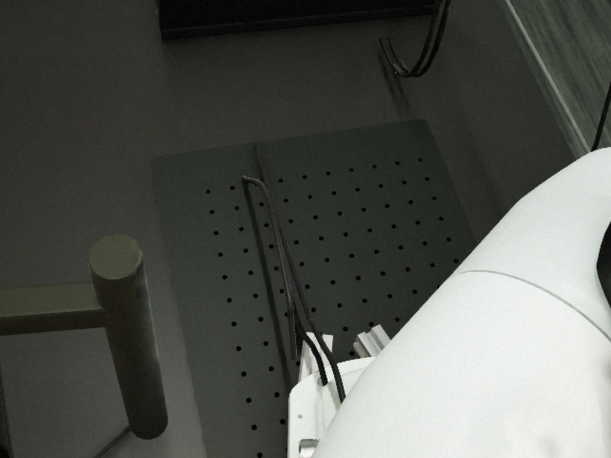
What's the range from the camera to the spot at pixel (415, 209)? No need to be exact.
Answer:
36in.
What's the range from the camera to the spot at pixel (40, 448)? No need to be exact.
Answer:
I'd say 30in.
Which is at less depth: the spot at pixel (585, 314) or the spot at pixel (127, 231)?
Answer:
The spot at pixel (585, 314) sits closer.
Is it more than 70in from the camera to the spot at pixel (291, 405)?
Answer:
no
Depth reading at the spot at pixel (2, 67)? No need to be exact.
Answer:
About 40in.
what depth is the spot at pixel (79, 205) at
No need to be exact.
Answer:
Maybe 36in.
Can you estimate how far the spot at pixel (585, 314) is from the spot at pixel (79, 205)? No need to be exact.
Answer:
~26in
